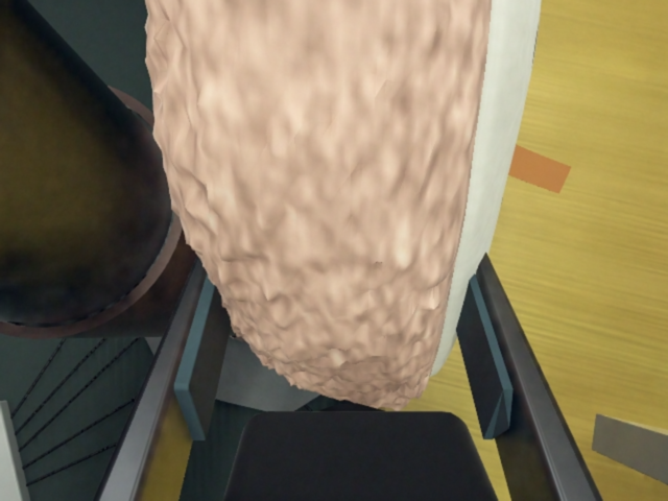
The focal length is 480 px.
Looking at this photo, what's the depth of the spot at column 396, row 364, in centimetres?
~12.3 cm
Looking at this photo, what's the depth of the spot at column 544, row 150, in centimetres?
~37.8 cm
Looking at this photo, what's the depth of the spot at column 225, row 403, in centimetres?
~107.4 cm
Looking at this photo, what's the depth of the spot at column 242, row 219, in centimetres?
~9.4 cm
